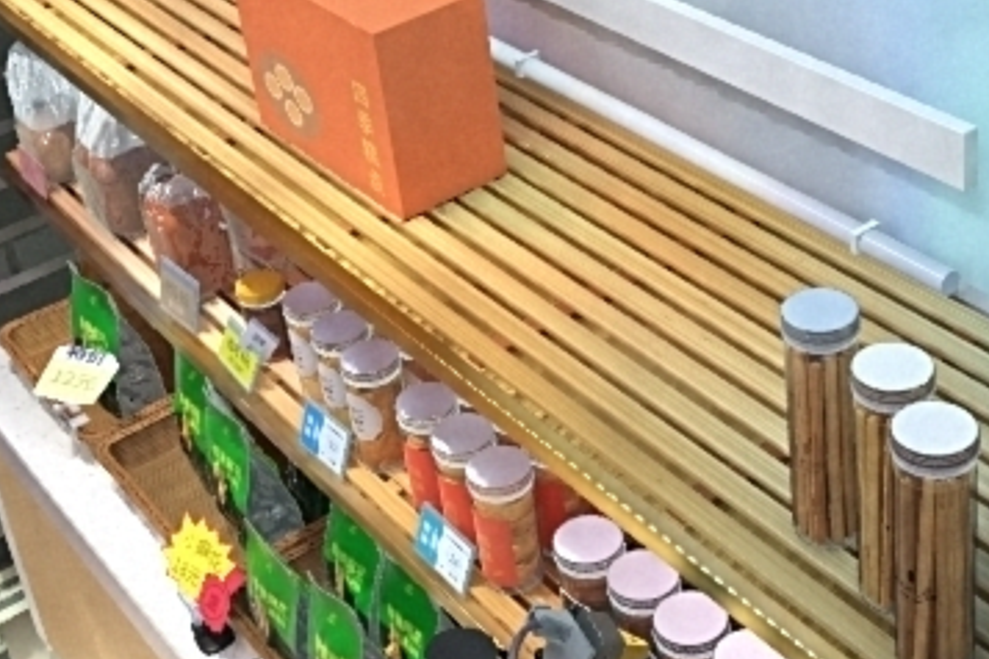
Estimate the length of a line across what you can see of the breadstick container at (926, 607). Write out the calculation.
True size ≈ 5.1 cm
Edges: (894, 571), (975, 571)
Size in pixels = 975 - 894 = 81 px
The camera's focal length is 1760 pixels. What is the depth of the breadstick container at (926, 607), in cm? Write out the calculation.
Distance from the camera = focal length × true size / size in pixels = 1760 × 5.1 / 81 = 110.8 cm
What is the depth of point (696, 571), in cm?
134.9
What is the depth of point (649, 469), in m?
1.422
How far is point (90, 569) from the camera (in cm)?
258.5
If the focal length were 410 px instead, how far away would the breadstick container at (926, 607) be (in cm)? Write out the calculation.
Distance from the camera = focal length × true size / size in pixels = 410 × 5.1 / 81 = 25.8 cm
